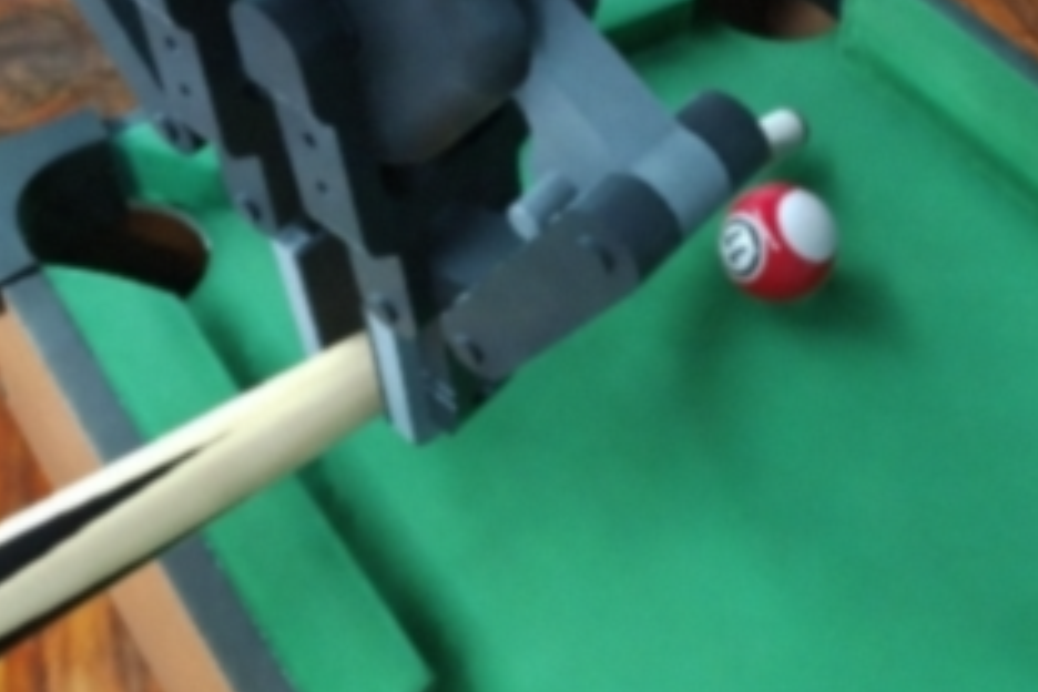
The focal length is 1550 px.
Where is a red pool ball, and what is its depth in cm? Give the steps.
Position in the image: (783, 264)
Edges: (719, 242), (838, 242)
Span in the image = 838 − 719 = 119 px
Real span ≈ 2.4 cm
Depth = focal length × real span / span in the image = 1550 × 2.4 / 119 = 31.3 cm
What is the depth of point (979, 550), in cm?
28.6
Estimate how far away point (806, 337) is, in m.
0.321
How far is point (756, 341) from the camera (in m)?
0.319
